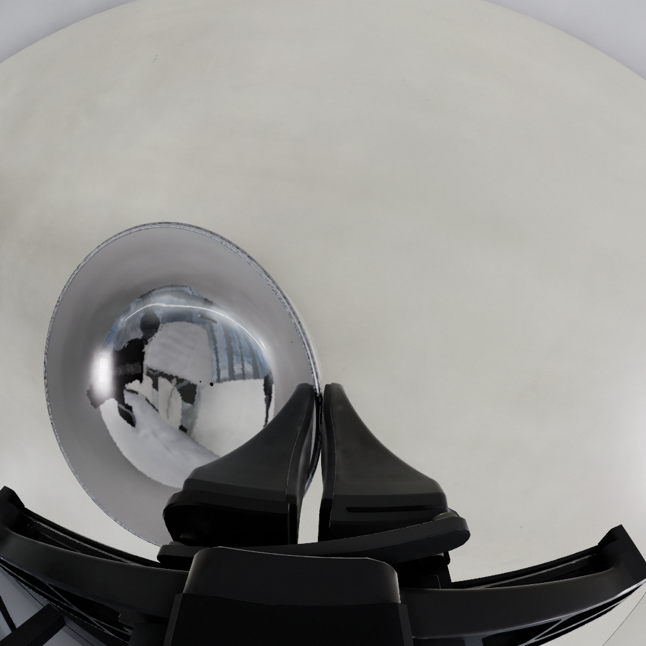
Tell me which of the surface at [11, 372] and the surface at [152, 347] sits nearer to the lens. the surface at [152, 347]
distance from the surface at [236, 270] to the surface at [162, 508]? 12.4 centimeters
What's the camera's distance to the surface at [60, 404]? 12.8 centimeters
Report the depth difference of the surface at [249, 147] with respect to the surface at [162, 508]. 6.3 centimeters
Please estimate how far the surface at [11, 372] lies from the surface at [60, 404]. 21.8 centimeters
Give me the depth of the surface at [205, 458]. 16.0 centimeters
For this image, is the surface at [236, 270] less than 9.8 centimeters away from the camera? Reply YES or NO. NO
